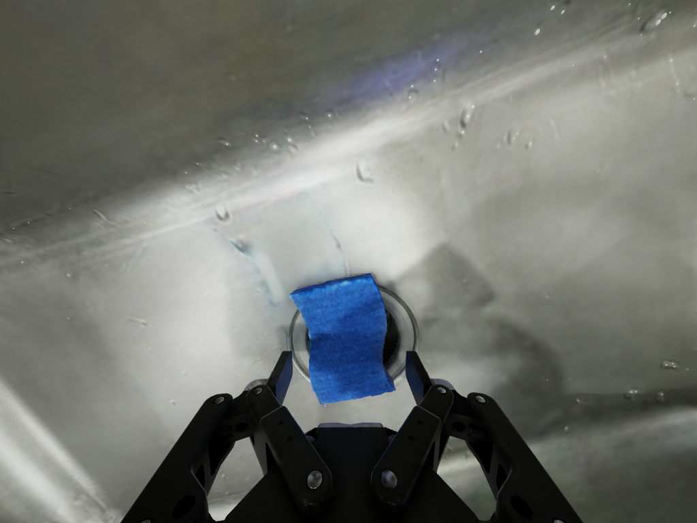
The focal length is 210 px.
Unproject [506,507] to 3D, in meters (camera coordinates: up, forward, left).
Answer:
(-0.078, 0.065, -0.050)

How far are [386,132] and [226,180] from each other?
114 mm

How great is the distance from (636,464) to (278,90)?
416 mm

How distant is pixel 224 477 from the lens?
0.726ft

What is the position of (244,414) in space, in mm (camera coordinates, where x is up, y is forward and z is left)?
(-78, 105, 53)

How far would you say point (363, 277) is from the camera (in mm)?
158

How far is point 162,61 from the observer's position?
7.9cm

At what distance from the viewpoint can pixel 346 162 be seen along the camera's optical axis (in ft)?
0.467

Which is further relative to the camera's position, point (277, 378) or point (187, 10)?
point (277, 378)

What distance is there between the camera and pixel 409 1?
85 mm

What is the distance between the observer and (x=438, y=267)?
17.0cm

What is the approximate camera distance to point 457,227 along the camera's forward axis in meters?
0.159

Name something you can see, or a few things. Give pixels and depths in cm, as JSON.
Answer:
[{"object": "blue sponge cloth", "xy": [358, 351], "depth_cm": 17.0}]

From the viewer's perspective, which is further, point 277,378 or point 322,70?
point 277,378

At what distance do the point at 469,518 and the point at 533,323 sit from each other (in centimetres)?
17.1

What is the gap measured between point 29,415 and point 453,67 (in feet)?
1.494

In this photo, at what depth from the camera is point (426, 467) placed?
79 millimetres

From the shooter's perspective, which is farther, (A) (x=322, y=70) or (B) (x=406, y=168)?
(B) (x=406, y=168)
